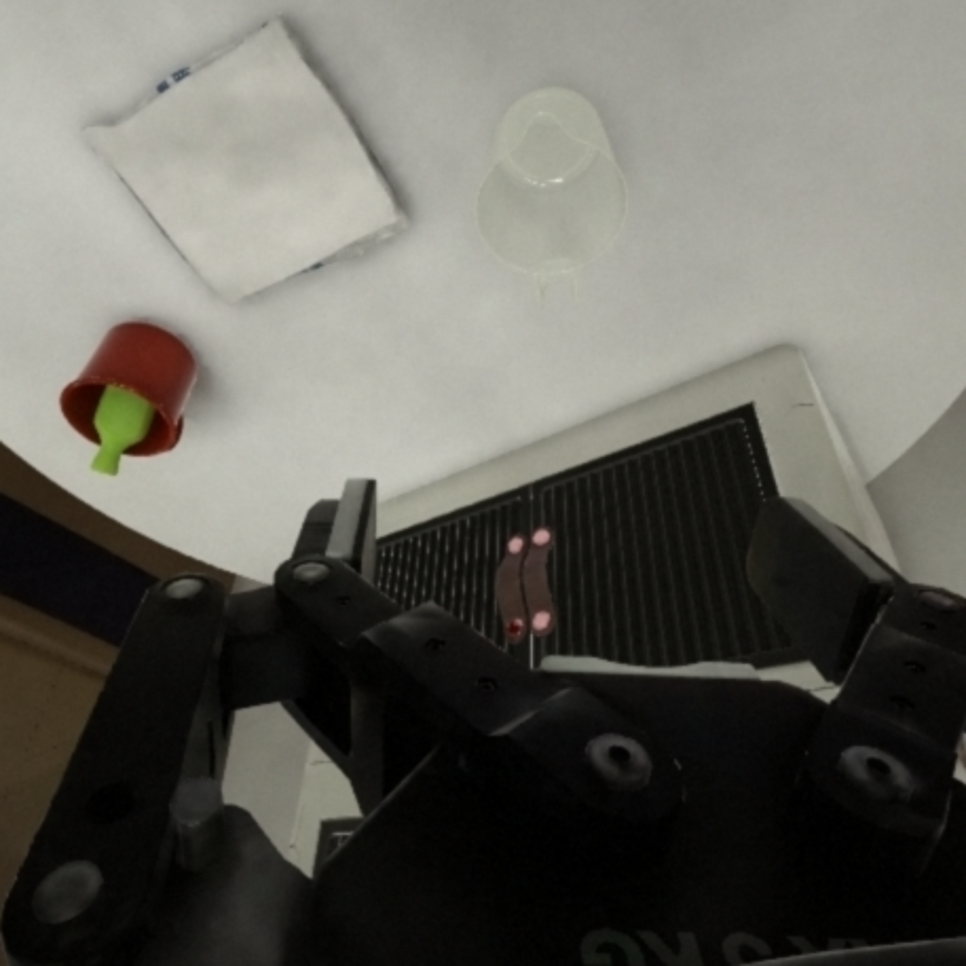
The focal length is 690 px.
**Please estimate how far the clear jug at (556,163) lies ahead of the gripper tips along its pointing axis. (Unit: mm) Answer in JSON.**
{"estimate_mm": 330}

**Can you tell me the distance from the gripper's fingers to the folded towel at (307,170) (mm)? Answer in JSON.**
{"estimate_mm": 355}

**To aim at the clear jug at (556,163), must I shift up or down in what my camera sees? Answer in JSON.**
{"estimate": "up"}

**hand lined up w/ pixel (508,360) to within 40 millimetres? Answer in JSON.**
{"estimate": false}

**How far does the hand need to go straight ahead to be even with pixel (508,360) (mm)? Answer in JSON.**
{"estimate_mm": 414}

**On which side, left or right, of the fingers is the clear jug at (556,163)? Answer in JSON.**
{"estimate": "right"}

